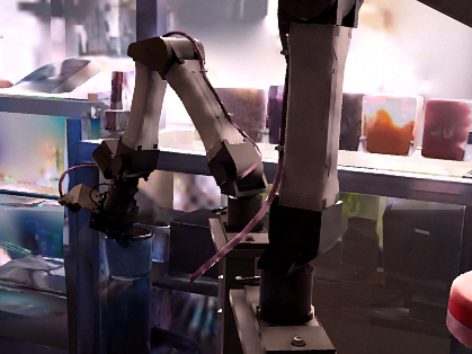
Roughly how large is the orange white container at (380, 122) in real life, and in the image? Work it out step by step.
True size ≈ 13.6 cm
Edge pixels: (389, 154), (393, 94)
Apparent size = √((393 - 389)² + (154 - 94)²) = 60 px
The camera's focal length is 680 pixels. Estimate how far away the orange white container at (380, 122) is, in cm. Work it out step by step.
Depth = focal length × true size / apparent size = 680 × 13.6 / 60 = 154.1 cm
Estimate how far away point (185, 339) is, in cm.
196.5
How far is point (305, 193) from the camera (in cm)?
73.5
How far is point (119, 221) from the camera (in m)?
1.498
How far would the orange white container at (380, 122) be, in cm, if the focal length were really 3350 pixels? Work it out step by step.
Depth = focal length × true size / apparent size = 3350 × 13.6 / 60 = 759.3 cm
